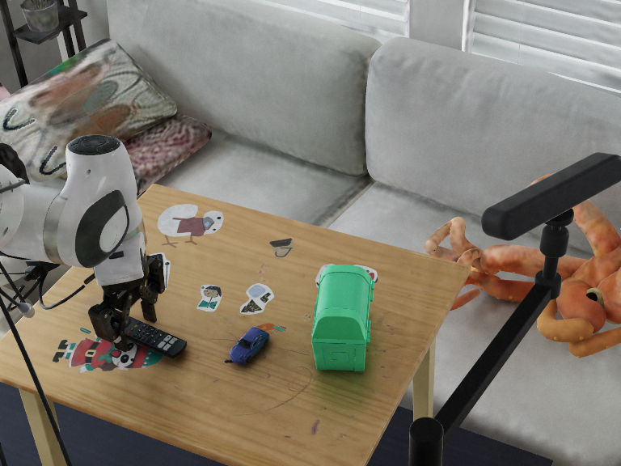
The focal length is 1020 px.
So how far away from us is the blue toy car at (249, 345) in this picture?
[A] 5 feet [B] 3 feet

[A] 5 feet

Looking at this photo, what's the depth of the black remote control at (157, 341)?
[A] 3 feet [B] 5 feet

[B] 5 feet

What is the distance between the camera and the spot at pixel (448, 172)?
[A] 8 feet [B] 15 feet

[A] 8 feet

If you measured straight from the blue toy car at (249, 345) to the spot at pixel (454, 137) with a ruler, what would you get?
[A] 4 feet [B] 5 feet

[A] 4 feet

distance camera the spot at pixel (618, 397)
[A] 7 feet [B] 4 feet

[A] 7 feet

